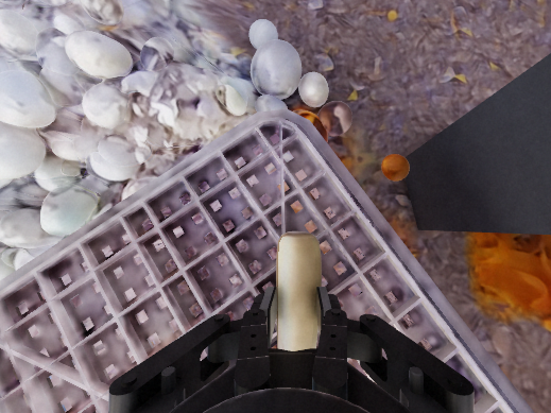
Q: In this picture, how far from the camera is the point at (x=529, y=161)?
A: 8.0 inches
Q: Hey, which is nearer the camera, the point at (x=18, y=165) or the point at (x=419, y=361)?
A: the point at (x=419, y=361)
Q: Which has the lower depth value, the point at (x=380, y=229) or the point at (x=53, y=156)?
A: the point at (x=380, y=229)
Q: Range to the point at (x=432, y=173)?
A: 14.6 inches
